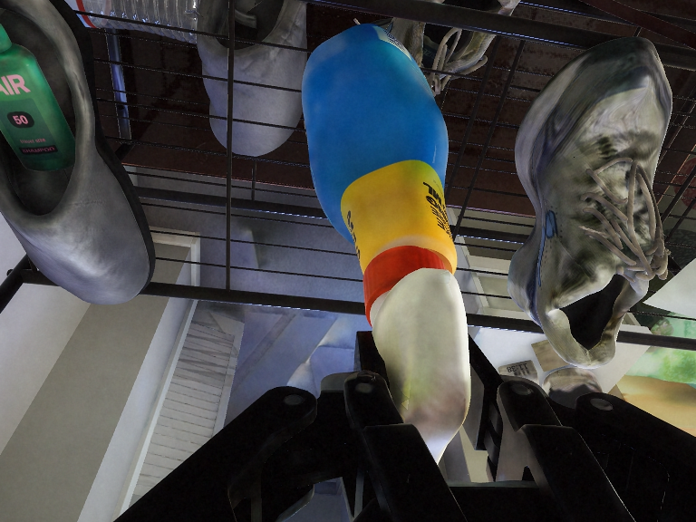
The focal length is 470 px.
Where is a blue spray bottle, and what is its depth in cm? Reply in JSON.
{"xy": [373, 207], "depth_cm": 20.1}
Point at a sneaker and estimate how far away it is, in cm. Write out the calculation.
Pixel: (574, 262)
Endpoints: (583, 368), (601, 43)
Size in the image = sqrt((601 - 583)^2 + (368 - 43)^2) = 325 px
Real size ≈ 25.5 cm
Depth = focal length * real size / size in the image = 470 * 25.5 / 325 = 36.9 cm
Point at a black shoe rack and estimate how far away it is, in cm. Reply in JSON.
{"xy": [292, 301], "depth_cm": 48.3}
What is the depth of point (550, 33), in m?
0.329
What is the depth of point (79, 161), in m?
0.320
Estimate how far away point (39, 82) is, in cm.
30.2
